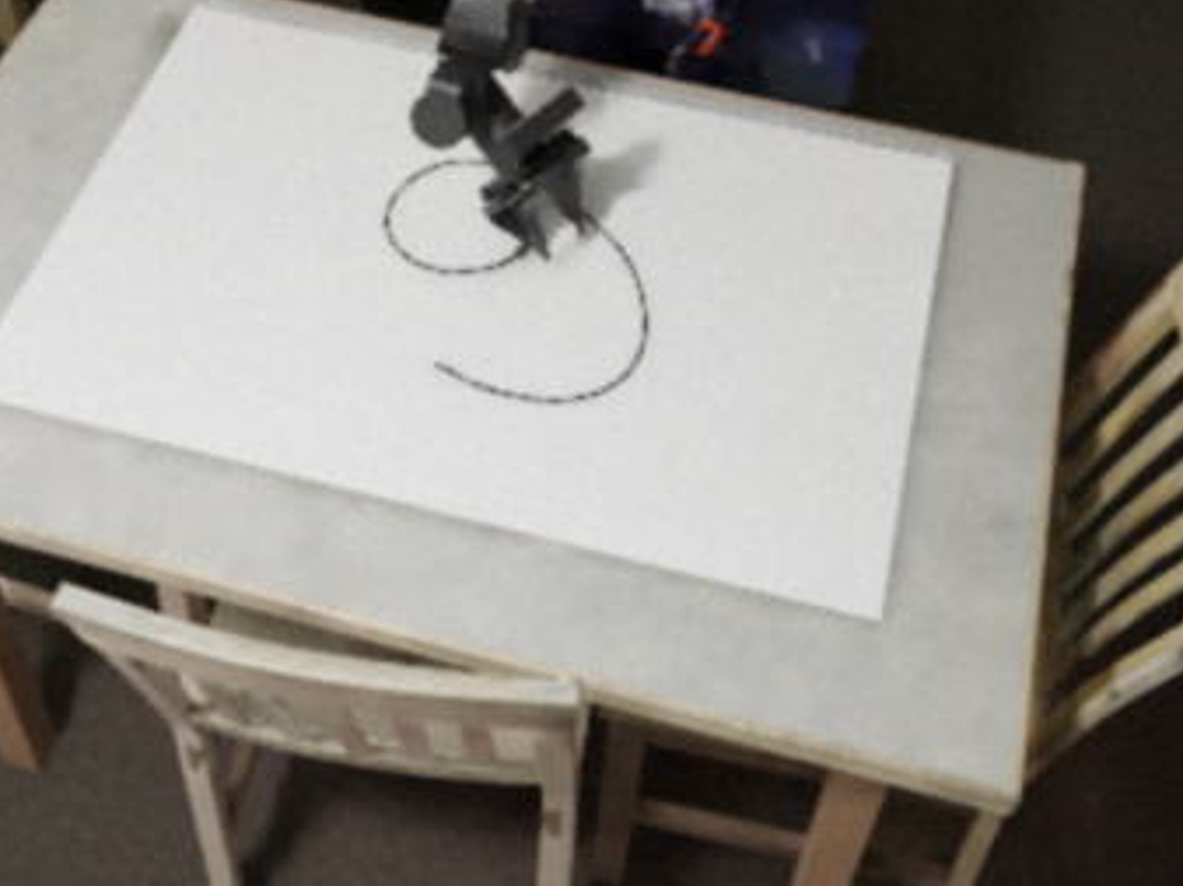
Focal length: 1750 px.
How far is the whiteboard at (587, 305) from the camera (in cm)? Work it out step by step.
True size ≈ 88.7 cm
Endpoints: (88, 181), (916, 387)
Apparent size = √((916 − 88)² + (387 − 181)²) = 853 px
Depth = focal length × true size ÷ apparent size = 1750 × 88.7 ÷ 853 = 182.0 cm
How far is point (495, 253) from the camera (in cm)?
181.1
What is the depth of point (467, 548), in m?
1.58
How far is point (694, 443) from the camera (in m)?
1.66
